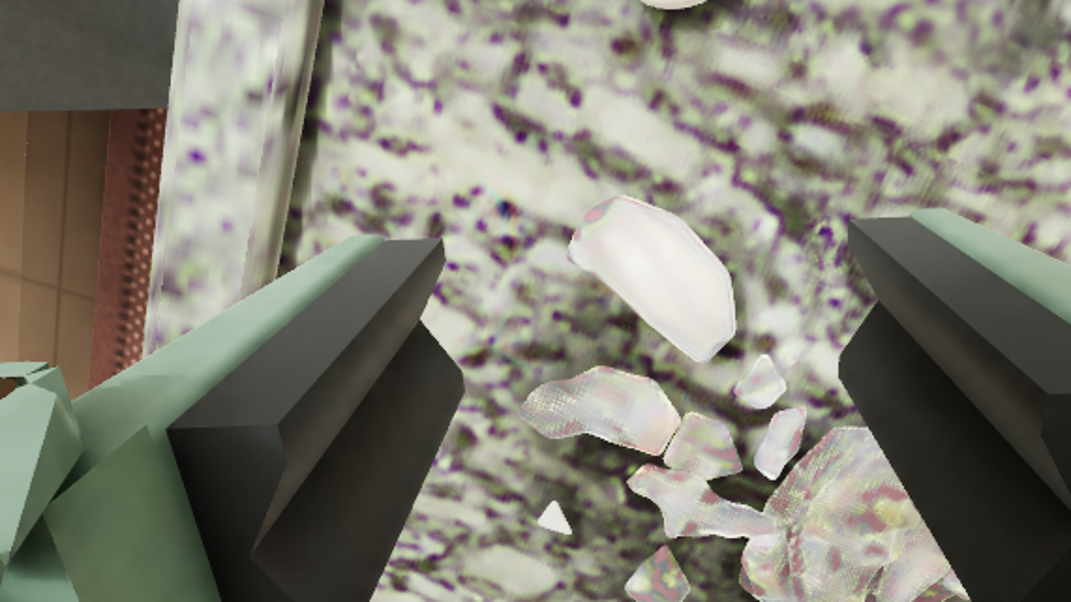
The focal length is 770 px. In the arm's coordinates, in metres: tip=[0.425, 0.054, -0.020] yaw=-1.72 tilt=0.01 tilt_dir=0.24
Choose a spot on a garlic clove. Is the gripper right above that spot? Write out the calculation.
Garlic clove: at (666, 267)
Going straight down, the gripper lands at: (643, 243)
Offset right in the image ≈ 0.004 m
Offset up in the image ≈ -0.004 m
Image right, in the arm's axes = (cos(yaw), sin(yaw)) = (cos(-1.72), sin(-1.72)) = (-0.149, -0.989)
Image up, in the arm's axes = (-sin(yaw), cos(yaw)) = (0.989, -0.149)
Move = offset right × image right + offset up × image up = 0.004 × (-0.149, -0.989) + (-0.004) × (0.989, -0.149) = (-0.005, -0.003) m
New position = tip + move = (0.425, 0.054) + (-0.005, -0.003) = (0.420, 0.051) m
Distance to move = √((-0.005)² + (-0.003)²) = 0.006 m
Lined up (within 0.02 m)? 0.006 < 0.02, so yes
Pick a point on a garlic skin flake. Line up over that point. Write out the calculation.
Garlic skin flake: at (844, 546)
Going straight down, the gripper lands at: (643, 243)
Offset right in the image ≈ 0.039 m
Offset up in the image ≈ -0.064 m
Image right, in the arm's axes = (cos(yaw), sin(yaw)) = (cos(-1.72), sin(-1.72)) = (-0.149, -0.989)
Image up, in the arm's axes = (-sin(yaw), cos(yaw)) = (0.989, -0.149)
Move = offset right × image right + offset up × image up = 0.039 × (-0.149, -0.989) + (-0.064) × (0.989, -0.149) = (-0.069, -0.029) m
New position = tip + move = (0.425, 0.054) + (-0.069, -0.029) = (0.356, 0.025) m
Distance to move = √((-0.069)² + (-0.029)²) = 0.075 m
Already lined up (within 0.02 m)? 0.075 ≥ 0.02, so no
